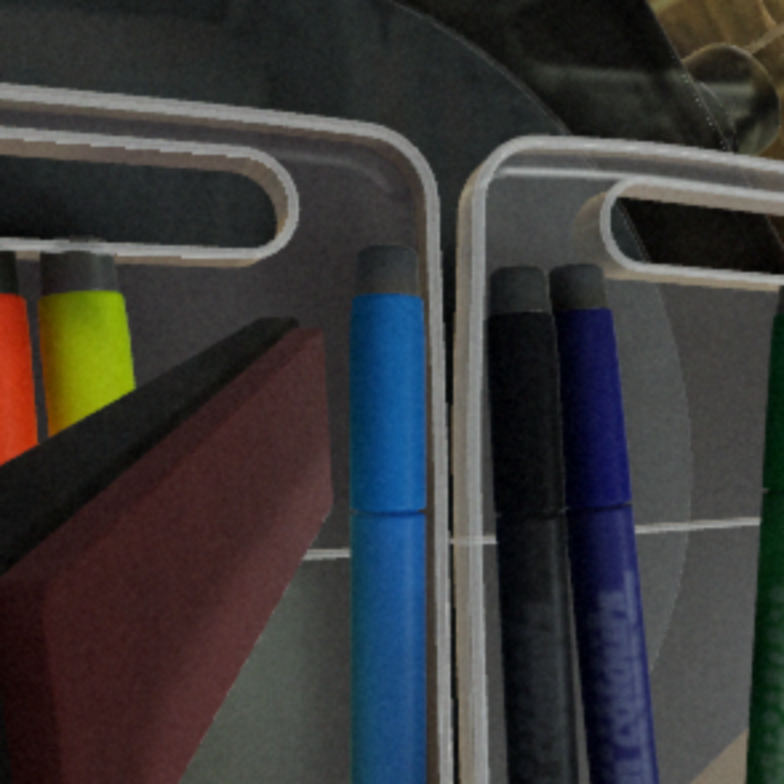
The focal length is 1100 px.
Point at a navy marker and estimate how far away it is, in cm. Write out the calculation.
Position in the image: (590, 558)
Endpoints: (587, 754), (655, 747)
Size in pixels = sqrt((655 - 587)^2 + (754 - 747)^2) = 68 px
Physical size: about 1.1 cm
Distance = focal length * physical size / size in pixels = 1100 * 1.1 / 68 = 17.8 cm
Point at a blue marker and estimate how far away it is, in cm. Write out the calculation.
Position in the image: (390, 756)
Endpoints: (349, 761), (426, 761)
Size in pixels = 426 - 349 = 77 px
Physical size: about 1.2 cm
Distance = focal length * physical size / size in pixels = 1100 * 1.2 / 77 = 17.1 cm
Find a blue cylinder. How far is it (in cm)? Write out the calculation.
Position in the image: (385, 340)
Endpoints: (388, 243), (388, 511)
Size in pixels = 511 - 243 = 268 px
Physical size: about 4.1 cm
Distance = focal length * physical size / size in pixels = 1100 * 4.1 / 268 = 16.8 cm
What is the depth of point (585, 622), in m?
0.181
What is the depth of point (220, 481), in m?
0.084
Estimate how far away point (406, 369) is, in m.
0.168
